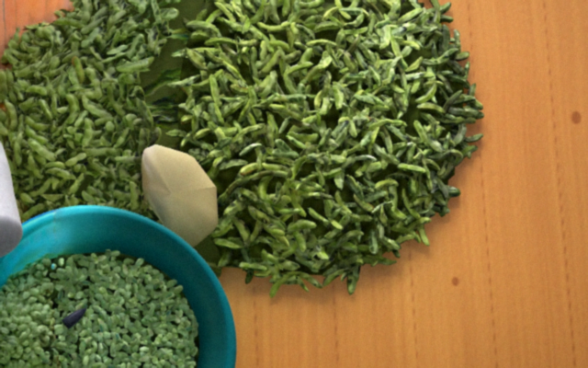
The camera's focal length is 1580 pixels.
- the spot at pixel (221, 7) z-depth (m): 2.53
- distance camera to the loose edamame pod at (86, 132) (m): 2.48
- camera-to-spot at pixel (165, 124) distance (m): 2.51
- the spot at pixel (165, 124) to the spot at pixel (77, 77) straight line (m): 0.16
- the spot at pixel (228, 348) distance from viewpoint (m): 2.37
